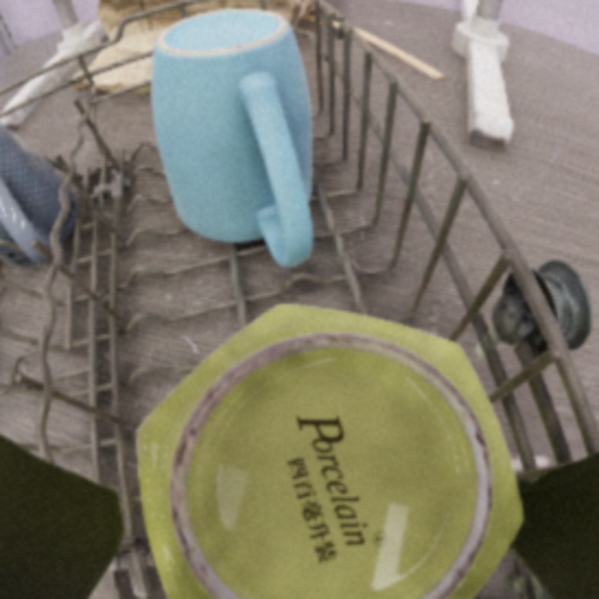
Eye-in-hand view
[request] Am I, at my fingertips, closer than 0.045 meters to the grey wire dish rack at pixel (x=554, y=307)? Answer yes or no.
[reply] No.
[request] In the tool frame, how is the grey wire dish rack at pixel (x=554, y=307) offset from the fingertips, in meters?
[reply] right 0.067; up 0.035; forward 0.026
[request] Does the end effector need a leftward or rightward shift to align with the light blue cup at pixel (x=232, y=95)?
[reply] left
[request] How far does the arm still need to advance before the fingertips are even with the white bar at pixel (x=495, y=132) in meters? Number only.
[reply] 0.180
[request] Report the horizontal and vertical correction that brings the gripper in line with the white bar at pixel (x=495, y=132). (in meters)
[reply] right 0.134; up 0.144
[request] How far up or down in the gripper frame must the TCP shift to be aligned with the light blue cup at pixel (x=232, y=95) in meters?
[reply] up 0.112
